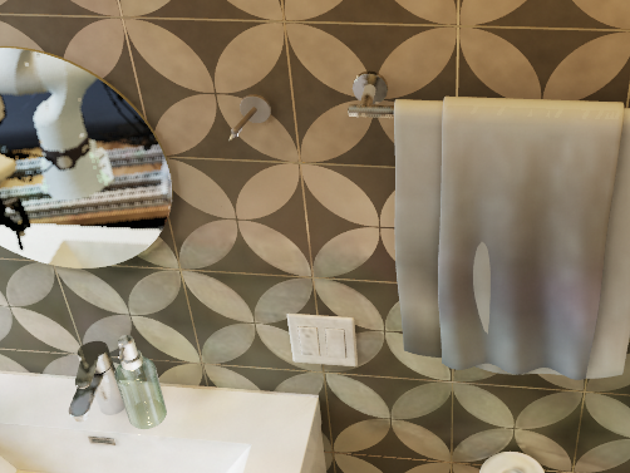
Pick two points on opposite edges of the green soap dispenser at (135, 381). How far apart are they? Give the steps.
True span ~ 7.0 cm
Edge pixels: (118, 388), (158, 374)
Apparent span = sqrt((158 - 118)**2 + (388 - 374)**2) = 42 px
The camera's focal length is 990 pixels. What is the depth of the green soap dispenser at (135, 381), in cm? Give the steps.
Depth = focal length * true span / apparent span = 990 * 7.0 / 42 = 165.0 cm
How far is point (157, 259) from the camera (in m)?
1.614
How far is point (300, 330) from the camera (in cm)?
166.9
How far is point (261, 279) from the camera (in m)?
1.612
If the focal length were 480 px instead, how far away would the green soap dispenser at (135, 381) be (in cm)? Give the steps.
Depth = focal length * true span / apparent span = 480 * 7.0 / 42 = 80.0 cm
